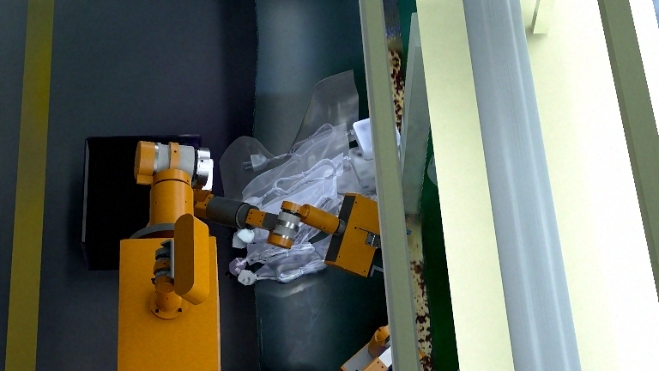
1. The surface at (x=615, y=238) — depth (cm)? No need to be exact.
279 centimetres
2. The surface at (x=614, y=227) — depth (cm)? No need to be exact.
281 centimetres
3. The surface at (x=202, y=252) — depth (cm)? No need to be exact.
258 centimetres
4. The surface at (x=291, y=227) — depth (cm)? No need to be exact.
315 centimetres
5. The surface at (x=221, y=283) — depth (cm)? No need to be exact.
426 centimetres
